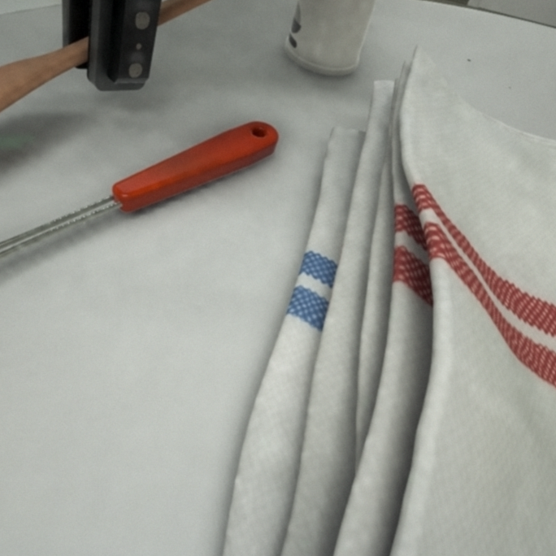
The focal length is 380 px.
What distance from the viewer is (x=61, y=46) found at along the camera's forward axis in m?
0.17

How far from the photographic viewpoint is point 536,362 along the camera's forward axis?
86 mm

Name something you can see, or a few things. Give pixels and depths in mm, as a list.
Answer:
- white small bottle (332,14): 184 mm
- wooden spoon (1,95): 112 mm

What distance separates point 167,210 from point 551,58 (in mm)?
318

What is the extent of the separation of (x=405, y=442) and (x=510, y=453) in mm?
17

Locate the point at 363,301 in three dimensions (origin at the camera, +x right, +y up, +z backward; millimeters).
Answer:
(21, -6, -95)

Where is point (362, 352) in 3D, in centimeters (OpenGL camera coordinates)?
(1.7, -1.5, -7.8)

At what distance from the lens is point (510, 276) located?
0.323ft

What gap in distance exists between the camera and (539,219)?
117 mm

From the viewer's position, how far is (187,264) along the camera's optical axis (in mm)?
123

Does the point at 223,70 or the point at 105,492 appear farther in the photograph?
the point at 223,70

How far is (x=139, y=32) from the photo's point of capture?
0.12 m

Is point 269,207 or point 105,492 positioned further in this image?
point 269,207

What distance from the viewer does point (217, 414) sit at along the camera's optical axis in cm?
10.0

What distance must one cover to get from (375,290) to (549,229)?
0.07 meters

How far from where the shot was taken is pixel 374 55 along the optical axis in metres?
0.23

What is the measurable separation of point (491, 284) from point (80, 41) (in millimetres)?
152

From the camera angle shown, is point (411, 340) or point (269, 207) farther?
point (269, 207)
